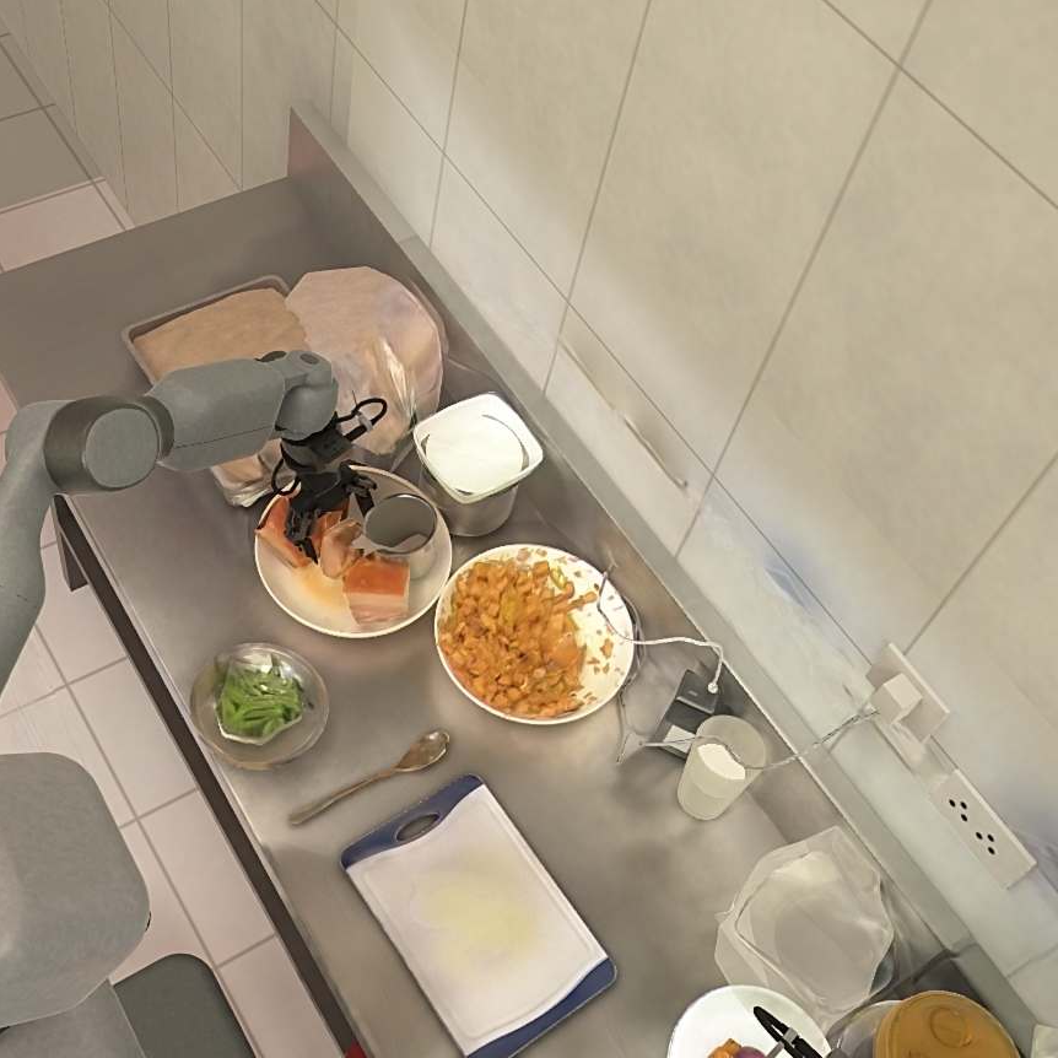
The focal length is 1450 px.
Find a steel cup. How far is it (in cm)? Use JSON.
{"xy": [382, 523], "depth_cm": 192.9}
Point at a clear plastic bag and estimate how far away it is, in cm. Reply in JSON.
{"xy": [829, 965], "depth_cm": 161.1}
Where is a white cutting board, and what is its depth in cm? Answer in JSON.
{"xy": [486, 932], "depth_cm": 166.9}
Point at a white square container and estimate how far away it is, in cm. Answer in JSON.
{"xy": [476, 459], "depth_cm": 198.0}
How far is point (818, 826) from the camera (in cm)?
170.5
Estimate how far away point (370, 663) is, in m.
1.871
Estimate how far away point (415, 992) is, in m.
1.631
